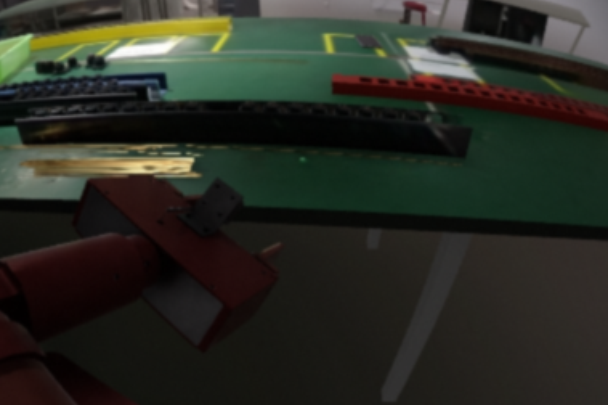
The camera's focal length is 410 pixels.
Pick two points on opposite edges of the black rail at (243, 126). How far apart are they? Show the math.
Real size ≈ 8.1 cm
Edges: (243, 144), (244, 100)
Apparent size = sqrt((244 - 243)^2 + (144 - 100)^2) = 44 px
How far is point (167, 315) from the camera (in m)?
0.264
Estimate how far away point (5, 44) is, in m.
1.412
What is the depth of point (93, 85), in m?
0.886
